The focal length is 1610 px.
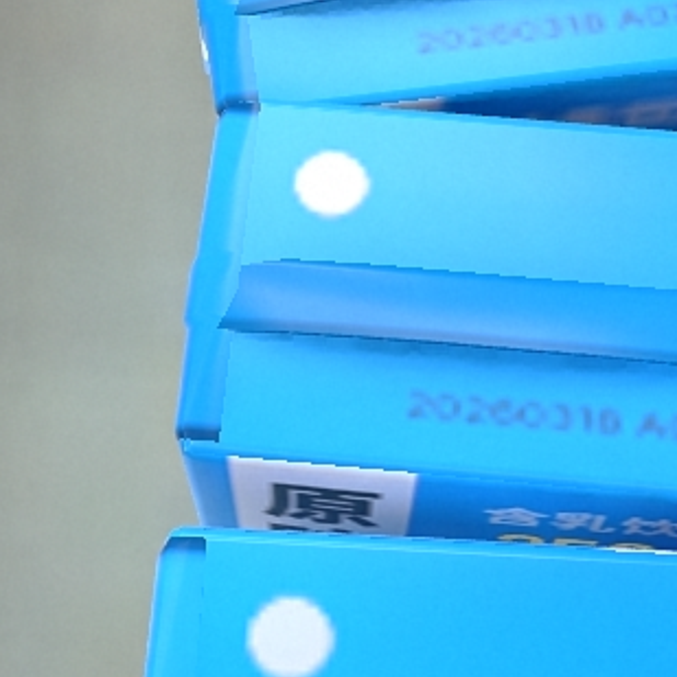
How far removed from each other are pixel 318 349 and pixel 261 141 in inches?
0.92

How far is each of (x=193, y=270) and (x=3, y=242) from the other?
0.406 ft

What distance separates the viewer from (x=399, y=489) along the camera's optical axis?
15.6 centimetres

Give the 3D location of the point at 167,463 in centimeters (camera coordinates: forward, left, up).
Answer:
(26.2, 2.8, -2.0)

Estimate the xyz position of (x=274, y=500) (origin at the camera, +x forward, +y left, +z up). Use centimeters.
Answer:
(16.3, 0.6, -1.6)

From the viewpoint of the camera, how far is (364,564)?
0.148m

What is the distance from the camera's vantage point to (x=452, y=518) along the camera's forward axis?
162mm

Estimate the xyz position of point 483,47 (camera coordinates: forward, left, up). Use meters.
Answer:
(0.169, -0.015, 0.031)

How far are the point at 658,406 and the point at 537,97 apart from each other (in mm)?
36

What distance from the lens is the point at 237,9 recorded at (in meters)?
0.170

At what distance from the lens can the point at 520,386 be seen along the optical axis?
155mm

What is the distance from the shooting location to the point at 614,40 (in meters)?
0.170

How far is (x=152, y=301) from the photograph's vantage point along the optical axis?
10.72 inches

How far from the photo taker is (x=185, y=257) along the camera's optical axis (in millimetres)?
275

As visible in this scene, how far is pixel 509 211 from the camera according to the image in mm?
162
